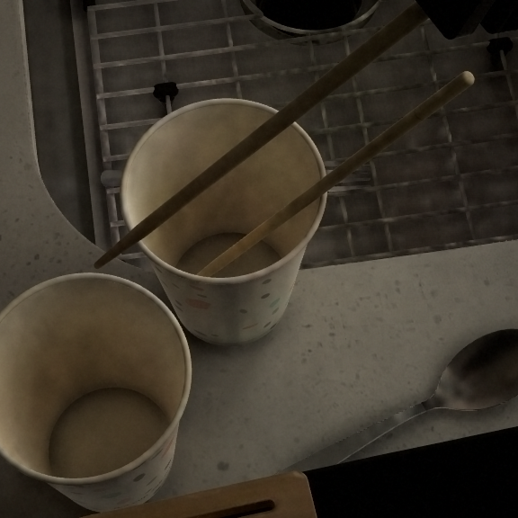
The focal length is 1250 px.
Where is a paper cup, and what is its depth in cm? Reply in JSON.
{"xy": [68, 416], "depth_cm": 59.7}
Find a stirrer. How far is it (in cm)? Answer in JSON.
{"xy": [354, 66], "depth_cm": 30.4}
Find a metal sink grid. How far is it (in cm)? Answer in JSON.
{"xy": [495, 44], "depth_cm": 93.7}
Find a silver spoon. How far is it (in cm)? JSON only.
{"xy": [499, 360], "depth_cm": 60.2}
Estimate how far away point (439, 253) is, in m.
0.634
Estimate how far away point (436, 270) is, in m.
0.630
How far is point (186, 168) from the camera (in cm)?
57.9
